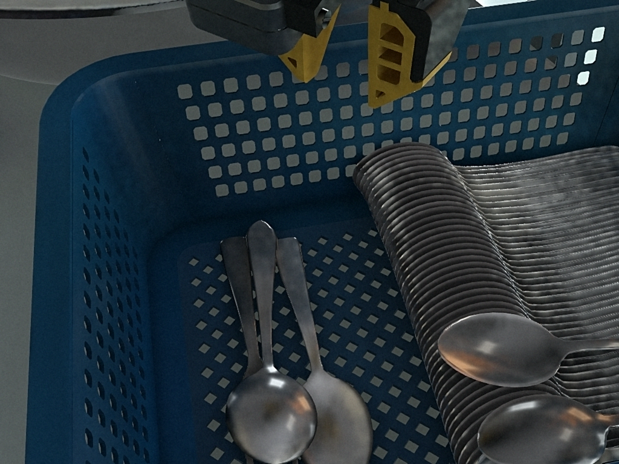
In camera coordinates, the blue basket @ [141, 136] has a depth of 45.2 centimetres.
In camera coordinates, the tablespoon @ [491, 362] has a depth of 37.4 centimetres.
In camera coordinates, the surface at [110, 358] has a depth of 36.5 centimetres.
